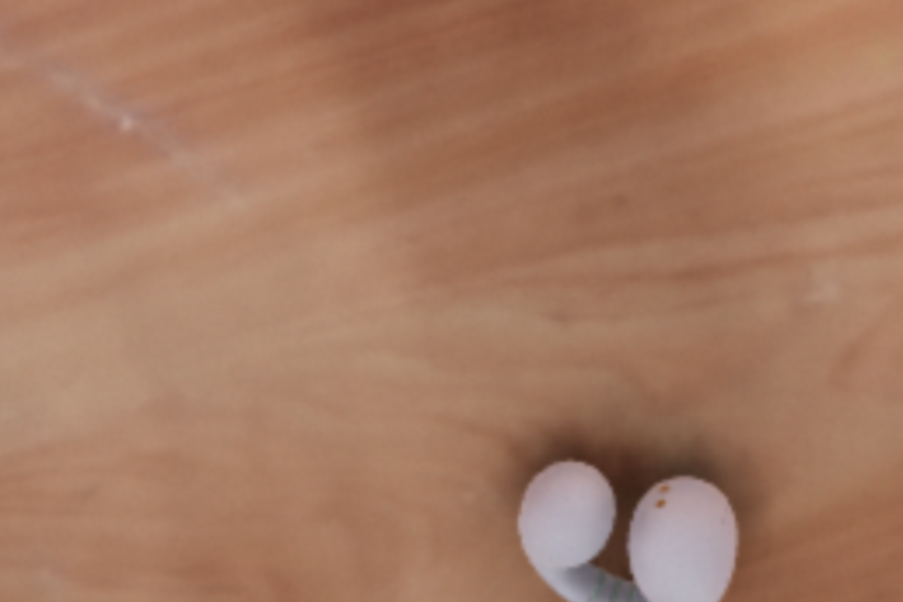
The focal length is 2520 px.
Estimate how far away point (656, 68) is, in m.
0.299
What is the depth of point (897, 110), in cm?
29.7
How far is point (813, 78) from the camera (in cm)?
29.7
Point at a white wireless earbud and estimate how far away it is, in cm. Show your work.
Position in the image: (694, 551)
Opposite edges: (521, 533), (734, 561)
Span in pixels = √((734 − 521)² + (561 − 533)²) = 215 px
Physical span ≈ 2.6 cm
Distance from the camera = focal length × physical span ÷ span in pixels = 2520 × 2.6 ÷ 215 = 30.5 cm
